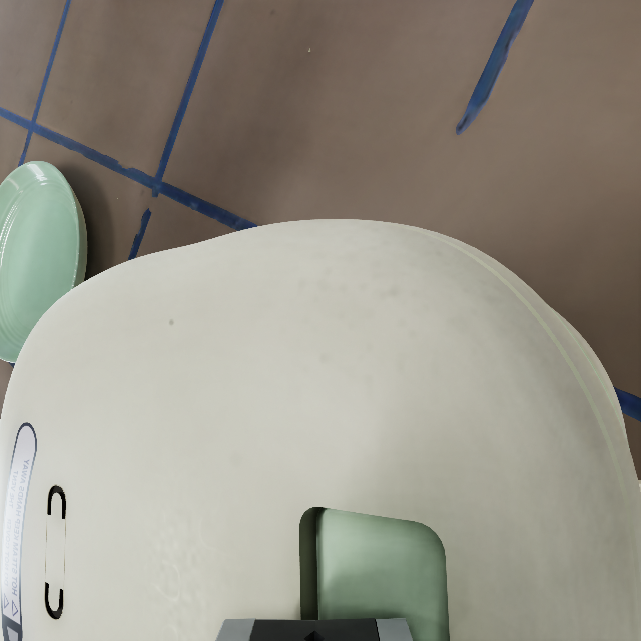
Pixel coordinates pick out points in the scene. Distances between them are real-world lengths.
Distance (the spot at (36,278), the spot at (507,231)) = 452 mm
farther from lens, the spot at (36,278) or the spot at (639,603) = the spot at (36,278)
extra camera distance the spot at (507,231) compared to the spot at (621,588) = 183 mm
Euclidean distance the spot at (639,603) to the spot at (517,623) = 21 mm
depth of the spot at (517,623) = 66 mm
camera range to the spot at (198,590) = 95 mm
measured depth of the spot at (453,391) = 73 mm
